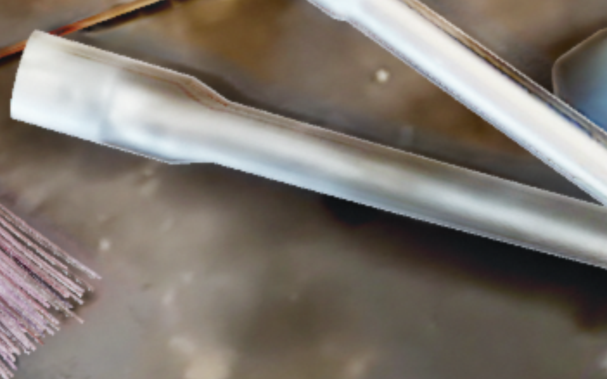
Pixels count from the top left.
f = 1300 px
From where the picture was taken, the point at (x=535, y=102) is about 0.326 m away.
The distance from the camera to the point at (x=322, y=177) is 0.350 m.
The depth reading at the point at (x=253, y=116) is 0.349 m.
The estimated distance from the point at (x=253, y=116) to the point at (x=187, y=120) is 0.018 m.
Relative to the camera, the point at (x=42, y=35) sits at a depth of 0.346 m.
